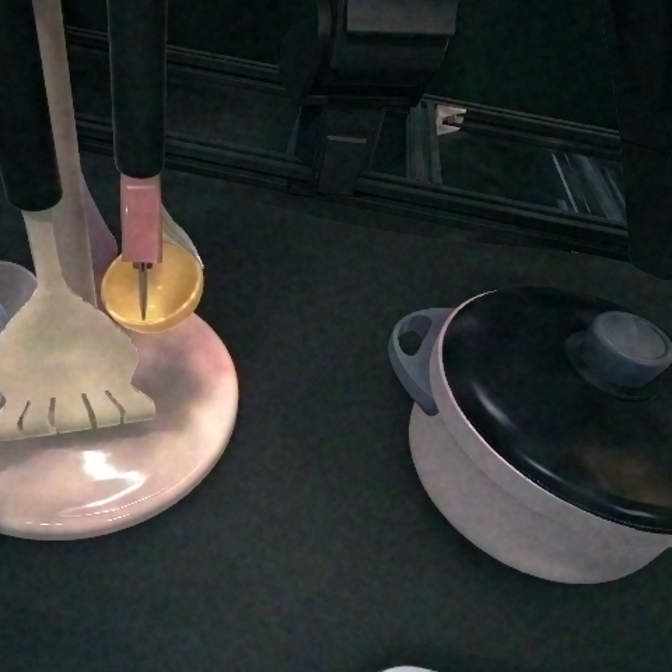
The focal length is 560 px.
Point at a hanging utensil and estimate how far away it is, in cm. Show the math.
Location: (140, 139)
Edge pixels: (114, 160), (164, 160)
Size in the image = 164 − 114 = 50 px
Physical size ≈ 1.3 cm
Depth = focal length × physical size / size in the image = 560 × 1.3 / 50 = 14.6 cm
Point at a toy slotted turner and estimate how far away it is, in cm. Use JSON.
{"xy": [62, 333], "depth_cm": 16.4}
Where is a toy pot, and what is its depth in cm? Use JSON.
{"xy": [447, 454], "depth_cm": 21.3}
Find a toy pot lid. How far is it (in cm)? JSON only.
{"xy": [535, 374], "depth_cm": 19.8}
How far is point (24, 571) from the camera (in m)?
0.20
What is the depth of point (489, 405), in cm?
19.1
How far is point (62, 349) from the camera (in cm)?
16.7
